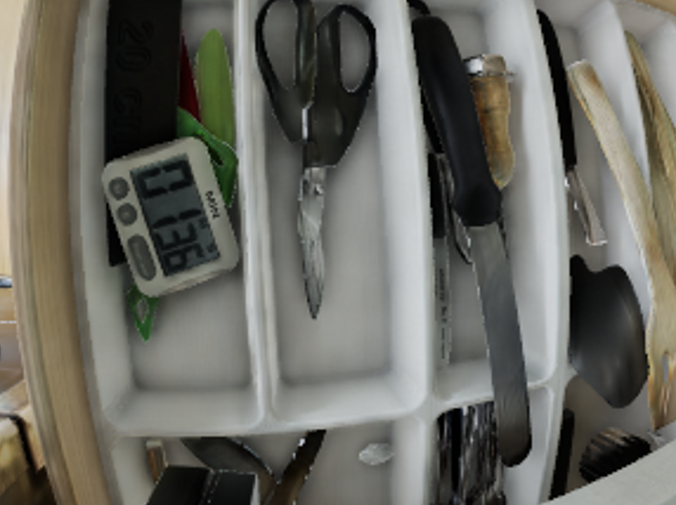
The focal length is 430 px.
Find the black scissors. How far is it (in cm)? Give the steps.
Position in the image: (301, 114)
Edge pixels: (316, 12), (316, 318)
Apparent size = 318 - 12 = 306 px
Physical size ≈ 18.9 cm
Depth = focal length * physical size / apparent size = 430 * 18.9 / 306 = 26.6 cm
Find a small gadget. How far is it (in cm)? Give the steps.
Position in the image: (185, 239)
Edge pixels: (148, 149), (194, 285)
Apparent size = sqrt((194 - 148)^2 + (285 - 149)^2) = 144 px
Physical size ≈ 8.1 cm
Depth = focal length * physical size / apparent size = 430 * 8.1 / 144 = 24.2 cm
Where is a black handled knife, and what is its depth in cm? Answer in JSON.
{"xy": [497, 289], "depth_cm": 23.3}
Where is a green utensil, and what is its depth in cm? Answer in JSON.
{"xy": [213, 105], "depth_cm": 25.8}
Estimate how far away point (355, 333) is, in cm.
26.7
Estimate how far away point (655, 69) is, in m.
0.29
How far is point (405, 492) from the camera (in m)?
0.24
